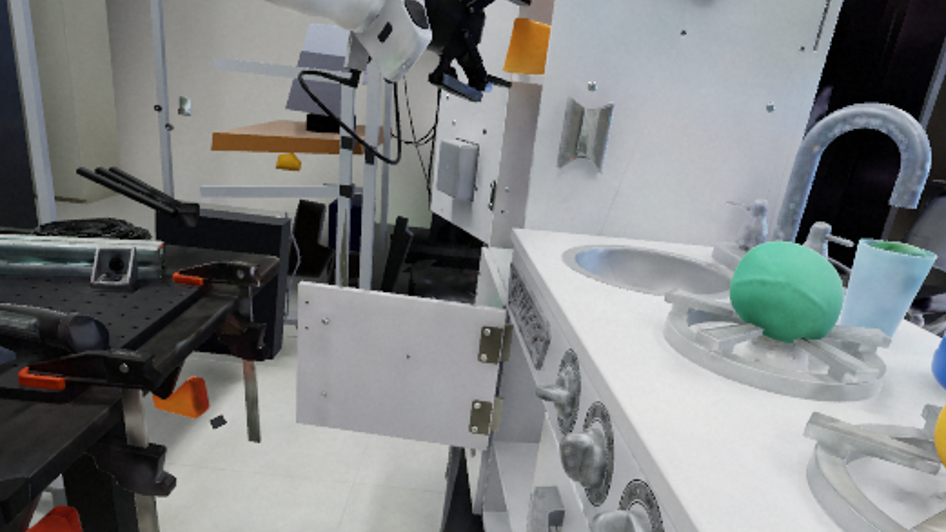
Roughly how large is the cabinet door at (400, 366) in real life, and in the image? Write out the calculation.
Physical size ≈ 23.8 cm
Endpoints: (297, 352), (497, 380)
Size in the image = sqrt((497 - 297)^2 + (380 - 352)^2) = 202 px
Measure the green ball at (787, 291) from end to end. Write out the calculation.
Physical size ≈ 5.8 cm
Endpoints: (769, 337), (805, 247)
Size in the image = sqrt((805 - 769)^2 + (337 - 247)^2) = 97 px
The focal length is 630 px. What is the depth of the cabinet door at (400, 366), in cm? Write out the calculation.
Distance = focal length * physical size / size in the image = 630 * 23.8 / 202 = 74.2 cm
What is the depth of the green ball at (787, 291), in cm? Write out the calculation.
Distance = focal length * physical size / size in the image = 630 * 5.8 / 97 = 37.7 cm
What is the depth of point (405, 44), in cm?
58.7
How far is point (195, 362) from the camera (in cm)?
219.0
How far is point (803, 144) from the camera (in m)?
0.55
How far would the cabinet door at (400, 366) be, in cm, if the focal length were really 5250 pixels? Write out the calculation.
Distance = focal length * physical size / size in the image = 5250 * 23.8 / 202 = 618.6 cm
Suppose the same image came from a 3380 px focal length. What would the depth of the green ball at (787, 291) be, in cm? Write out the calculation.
Distance = focal length * physical size / size in the image = 3380 * 5.8 / 97 = 202.1 cm
